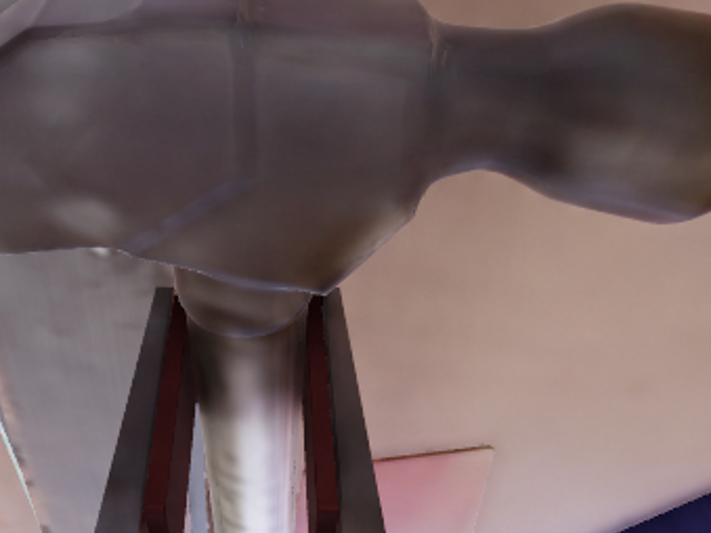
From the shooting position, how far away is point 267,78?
0.231 feet

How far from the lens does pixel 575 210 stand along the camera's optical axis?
0.195 metres

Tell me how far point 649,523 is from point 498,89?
12.57 inches

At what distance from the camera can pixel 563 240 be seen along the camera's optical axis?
20.2 cm

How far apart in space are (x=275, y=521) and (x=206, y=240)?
9.4cm

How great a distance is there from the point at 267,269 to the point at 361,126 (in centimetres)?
2.6

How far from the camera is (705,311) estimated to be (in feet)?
0.764

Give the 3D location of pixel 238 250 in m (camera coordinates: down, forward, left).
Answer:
(-0.002, 0.088, 0.016)

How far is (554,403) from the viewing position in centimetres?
26.4

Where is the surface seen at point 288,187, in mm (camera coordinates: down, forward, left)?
(-10, 81, 9)

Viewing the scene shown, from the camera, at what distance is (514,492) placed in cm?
31.3

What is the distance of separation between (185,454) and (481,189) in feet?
0.360

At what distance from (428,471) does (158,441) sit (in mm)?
208

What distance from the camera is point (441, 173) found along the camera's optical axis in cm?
8.6

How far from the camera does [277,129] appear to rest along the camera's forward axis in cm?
7.5

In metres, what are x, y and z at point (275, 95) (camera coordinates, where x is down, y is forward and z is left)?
(-0.019, 0.072, 0.009)

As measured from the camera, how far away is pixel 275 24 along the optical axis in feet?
0.228
